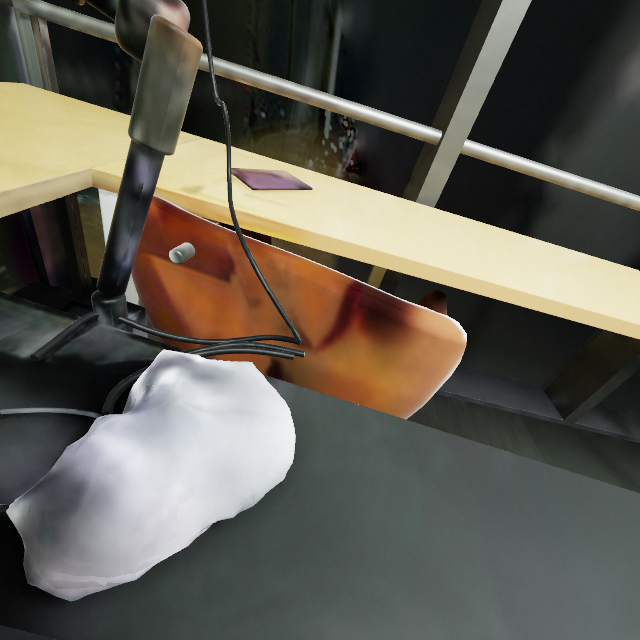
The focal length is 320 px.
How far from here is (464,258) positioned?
1.994 ft

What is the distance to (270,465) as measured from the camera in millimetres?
139

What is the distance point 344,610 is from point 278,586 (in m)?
0.03

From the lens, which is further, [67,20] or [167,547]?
[67,20]

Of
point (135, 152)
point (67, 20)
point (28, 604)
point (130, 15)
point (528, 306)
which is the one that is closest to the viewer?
point (28, 604)

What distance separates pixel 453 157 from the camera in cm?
88.9

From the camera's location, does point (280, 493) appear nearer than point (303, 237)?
Yes

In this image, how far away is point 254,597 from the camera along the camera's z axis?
0.418 ft

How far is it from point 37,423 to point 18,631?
8.8cm

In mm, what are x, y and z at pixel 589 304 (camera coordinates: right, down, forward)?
(497, -29, 584)

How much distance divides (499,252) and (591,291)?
0.631ft

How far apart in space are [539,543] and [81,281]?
1.56 metres

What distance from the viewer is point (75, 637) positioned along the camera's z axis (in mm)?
107

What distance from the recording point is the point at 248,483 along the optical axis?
0.13 m

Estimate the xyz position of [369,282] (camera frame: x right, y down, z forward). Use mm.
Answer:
(203, -154, 1303)

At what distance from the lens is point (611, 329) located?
0.58 metres

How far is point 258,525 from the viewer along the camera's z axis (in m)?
0.15
